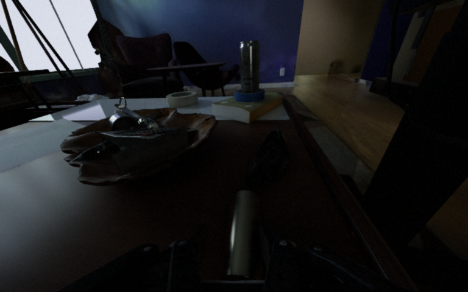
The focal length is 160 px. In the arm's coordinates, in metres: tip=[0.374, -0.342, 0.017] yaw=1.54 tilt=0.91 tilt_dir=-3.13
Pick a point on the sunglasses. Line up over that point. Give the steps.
Sunglasses: at (259, 169)
Where the gripper would land: (234, 247)
Error right in the picture ≈ 0.035 m
Error up in the picture ≈ 0.089 m
Picture right, in the arm's axes = (cos(yaw), sin(yaw)) = (cos(1.54), sin(1.54)) = (0.031, 1.000)
Picture up, in the arm's axes = (-sin(yaw), cos(yaw)) = (-1.000, 0.031)
Move = error right * picture right + error up * picture up = 0.035 * (0.031, 1.000) + 0.089 * (-1.000, 0.031) = (-0.088, 0.038) m
Goal = tip + move = (0.374, -0.342) + (-0.088, 0.038) = (0.286, -0.304) m
Length of the move = sqrt((-0.088)^2 + 0.038^2) = 0.096 m
Lined up before the move (within 0.02 m)? 0.096 >= 0.02, so no
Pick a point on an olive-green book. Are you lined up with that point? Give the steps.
Olive-green book: at (219, 107)
Where the gripper would land: (234, 247)
Error right in the picture ≈ -0.042 m
Error up in the picture ≈ 0.378 m
Picture right, in the arm's axes = (cos(yaw), sin(yaw)) = (cos(1.54), sin(1.54)) = (0.031, 1.000)
Picture up, in the arm's axes = (-sin(yaw), cos(yaw)) = (-1.000, 0.031)
Move = error right * picture right + error up * picture up = -0.042 * (0.031, 1.000) + 0.378 * (-1.000, 0.031) = (-0.379, -0.030) m
Goal = tip + move = (0.374, -0.342) + (-0.379, -0.030) = (-0.005, -0.372) m
Length of the move = sqrt((-0.379)^2 + (-0.030)^2) = 0.380 m
Lined up (within 0.02 m)? 0.380 >= 0.02, so no
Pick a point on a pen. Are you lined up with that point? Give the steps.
Pen: at (92, 150)
Where the gripper would land: (234, 247)
Error right in the picture ≈ -0.222 m
Error up in the picture ≈ 0.130 m
Picture right, in the arm's axes = (cos(yaw), sin(yaw)) = (cos(1.54), sin(1.54)) = (0.031, 1.000)
Picture up, in the arm's axes = (-sin(yaw), cos(yaw)) = (-1.000, 0.031)
Move = error right * picture right + error up * picture up = -0.222 * (0.031, 1.000) + 0.130 * (-1.000, 0.031) = (-0.137, -0.218) m
Goal = tip + move = (0.374, -0.342) + (-0.137, -0.218) = (0.237, -0.560) m
Length of the move = sqrt((-0.137)^2 + (-0.218)^2) = 0.257 m
Lined up (within 0.02 m)? 0.257 >= 0.02, so no
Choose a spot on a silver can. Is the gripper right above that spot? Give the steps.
Silver can: at (248, 72)
Where the gripper would land: (234, 247)
Error right in the picture ≈ 0.048 m
Error up in the picture ≈ 0.419 m
Picture right, in the arm's axes = (cos(yaw), sin(yaw)) = (cos(1.54), sin(1.54)) = (0.031, 1.000)
Picture up, in the arm's axes = (-sin(yaw), cos(yaw)) = (-1.000, 0.031)
Move = error right * picture right + error up * picture up = 0.048 * (0.031, 1.000) + 0.419 * (-1.000, 0.031) = (-0.418, 0.061) m
Goal = tip + move = (0.374, -0.342) + (-0.418, 0.061) = (-0.044, -0.281) m
Length of the move = sqrt((-0.418)^2 + 0.061^2) = 0.422 m
Lined up (within 0.02 m)? 0.422 >= 0.02, so no
